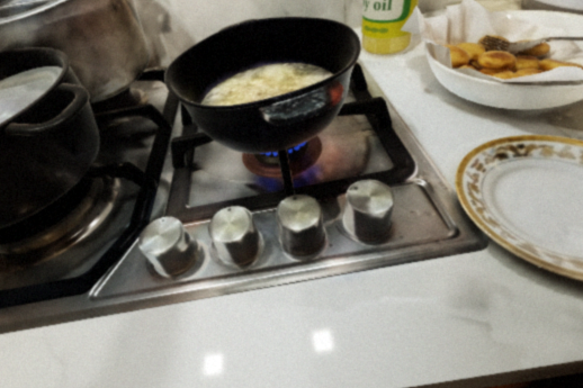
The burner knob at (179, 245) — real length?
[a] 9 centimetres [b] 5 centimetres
b
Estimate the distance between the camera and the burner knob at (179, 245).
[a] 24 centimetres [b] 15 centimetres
a
